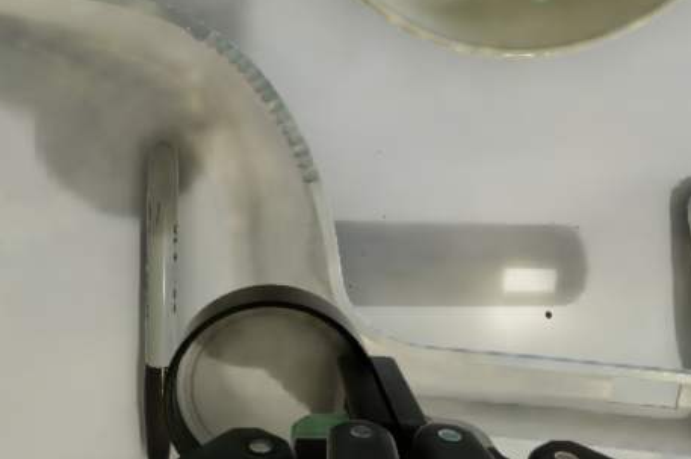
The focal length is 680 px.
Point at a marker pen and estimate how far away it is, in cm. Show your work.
Position in the image: (165, 337)
Edges: (160, 368), (163, 140)
Apparent size = √((163 − 160)² + (368 − 140)²) = 228 px
Real size ≈ 8.8 cm
Distance = focal length × real size / apparent size = 680 × 8.8 / 228 = 26.2 cm
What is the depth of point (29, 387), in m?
0.273
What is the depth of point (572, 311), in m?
0.271
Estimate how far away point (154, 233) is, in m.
0.248
